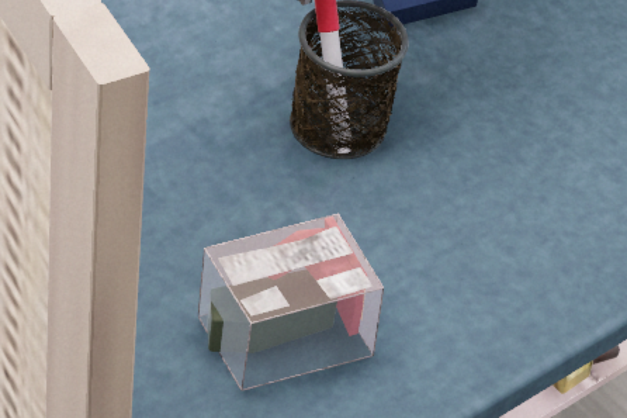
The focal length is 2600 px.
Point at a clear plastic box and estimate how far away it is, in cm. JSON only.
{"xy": [253, 293], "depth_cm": 192.6}
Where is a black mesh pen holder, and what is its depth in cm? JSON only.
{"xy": [367, 137], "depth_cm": 214.5}
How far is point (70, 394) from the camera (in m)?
0.867
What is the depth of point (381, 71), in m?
2.092
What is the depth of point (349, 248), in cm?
197.0
